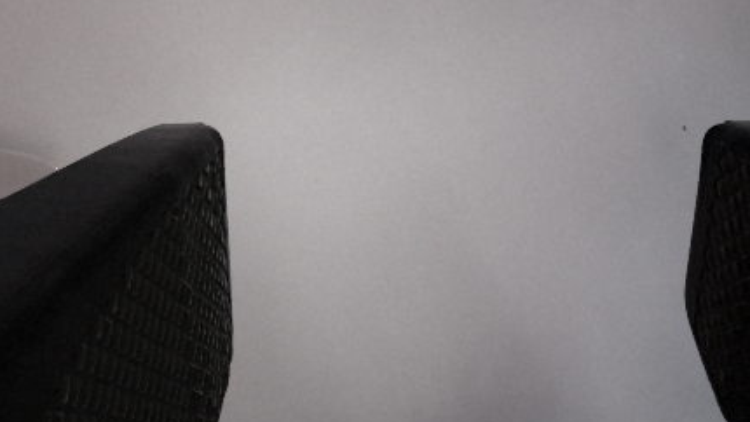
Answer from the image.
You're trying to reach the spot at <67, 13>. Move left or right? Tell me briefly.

It's left for the spot at <67, 13>.

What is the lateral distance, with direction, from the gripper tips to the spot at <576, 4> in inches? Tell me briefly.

3.9 inches to the right, more or less.

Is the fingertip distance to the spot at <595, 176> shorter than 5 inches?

no

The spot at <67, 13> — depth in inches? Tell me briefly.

11.1 inches.

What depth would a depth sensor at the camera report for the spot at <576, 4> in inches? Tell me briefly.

Close to 16.1 inches.

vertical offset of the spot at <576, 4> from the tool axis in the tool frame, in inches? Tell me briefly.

You'd move 2.2 inches down.

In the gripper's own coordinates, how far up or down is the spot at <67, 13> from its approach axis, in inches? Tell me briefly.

Move 1.2 inches down.

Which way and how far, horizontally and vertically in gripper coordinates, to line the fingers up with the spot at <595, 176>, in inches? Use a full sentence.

The gripper should go 3.9 inches to the right and 4.9 inches down.

